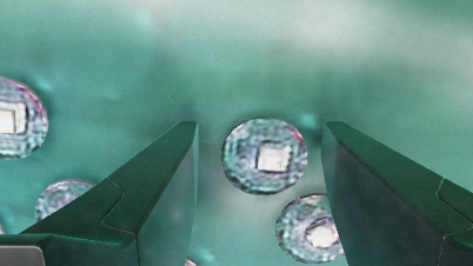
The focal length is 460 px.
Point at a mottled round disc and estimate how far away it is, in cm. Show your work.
Location: (271, 163)
Edges: (221, 155), (307, 155)
Size in pixels = 307 - 221 = 86 px
Actual size: about 2.1 cm
Depth = focal length * actual size / size in pixels = 460 * 2.1 / 86 = 11.2 cm
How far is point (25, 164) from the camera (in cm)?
11.6
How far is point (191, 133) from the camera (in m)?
0.10
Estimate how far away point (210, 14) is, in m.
0.10
